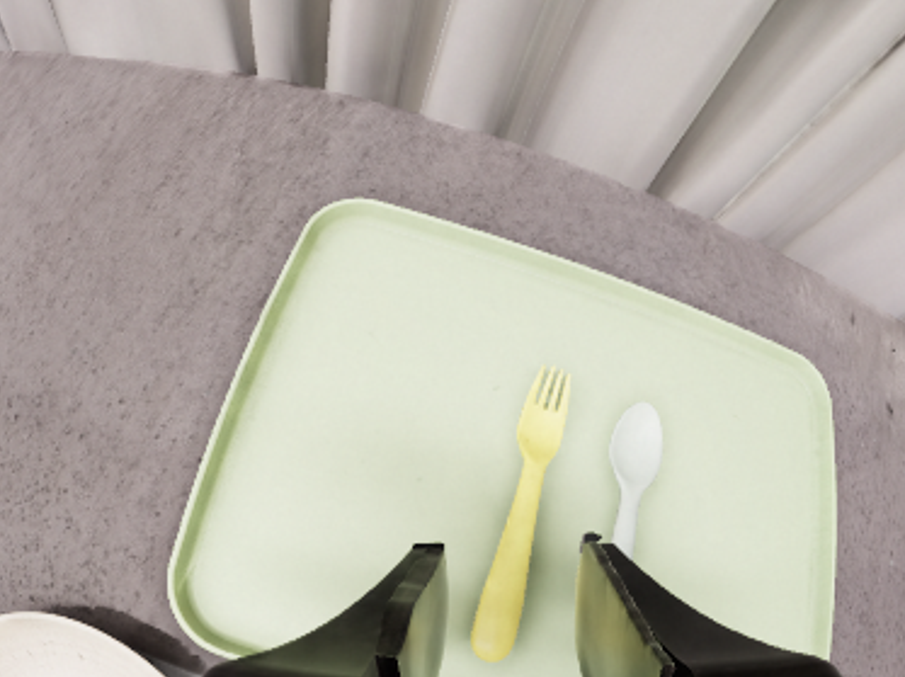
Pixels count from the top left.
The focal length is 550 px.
State the up/down offset of the yellow fork @ (x=505, y=600) from the gripper's pointing line in the gripper's own frame. I need it in centimeters. Just the number. Count down as positive.
+7.8
How far must the jaws travel forward to reach the level of the yellow fork @ (x=505, y=600) in centimeters? Just the number.
10.9
What's the image-vertical offset of the spot at pixel (x=612, y=355) from the gripper's line in the wrist camera in centimeters? Just the number. Use signs: + is down.
-2.1
I'm aiming for the spoon @ (x=629, y=433): left or right from here?
right
How far away from the fingertips is the spot at pixel (x=522, y=413) in centimeters? Just the number.
17.2
depth from camera for the spoon @ (x=629, y=433)
I need it in centimeters. Just the number.
30.6
Tell me which way, left or right, the TCP should go for the spot at pixel (x=612, y=355).
right
35 cm forward along the gripper axis — would that still leave it short of the spot at pixel (x=595, y=493)? Answer yes or no.
No.
